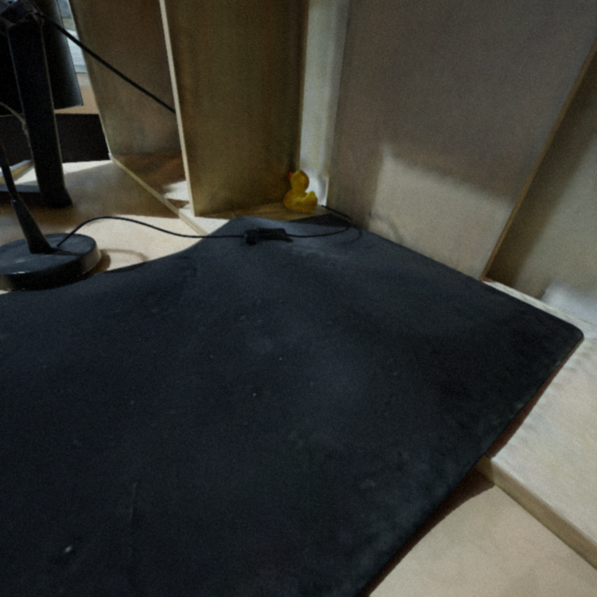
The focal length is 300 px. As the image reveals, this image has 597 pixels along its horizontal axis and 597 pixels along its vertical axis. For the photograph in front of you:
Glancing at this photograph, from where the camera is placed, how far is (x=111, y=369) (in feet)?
0.832

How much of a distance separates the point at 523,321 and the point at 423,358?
14.8 cm

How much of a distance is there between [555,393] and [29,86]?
0.753 metres

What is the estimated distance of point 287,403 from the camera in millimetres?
234

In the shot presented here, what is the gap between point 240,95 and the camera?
18.12 inches

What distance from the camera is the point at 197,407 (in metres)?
0.228

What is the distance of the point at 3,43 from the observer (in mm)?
566

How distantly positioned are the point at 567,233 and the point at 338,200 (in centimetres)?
32.6

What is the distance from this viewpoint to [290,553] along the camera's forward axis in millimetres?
160

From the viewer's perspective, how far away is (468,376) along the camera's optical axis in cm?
24.3

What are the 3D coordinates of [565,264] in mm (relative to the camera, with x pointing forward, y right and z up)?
(362, 326, 41)

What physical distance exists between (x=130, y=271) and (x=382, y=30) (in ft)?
1.482

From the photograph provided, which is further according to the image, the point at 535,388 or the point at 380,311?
the point at 380,311

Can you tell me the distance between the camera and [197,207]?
1.655ft

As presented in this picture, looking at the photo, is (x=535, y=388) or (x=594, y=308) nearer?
(x=535, y=388)

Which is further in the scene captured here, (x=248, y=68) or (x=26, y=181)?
(x=26, y=181)

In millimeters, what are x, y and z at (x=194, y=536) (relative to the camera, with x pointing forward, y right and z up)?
(164, -57, -132)

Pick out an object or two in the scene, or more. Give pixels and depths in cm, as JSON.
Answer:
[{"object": "black gooseneck fixture", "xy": [22, 255], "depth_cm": 36.1}, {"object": "lamp cord switch", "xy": [262, 235], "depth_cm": 39.4}]
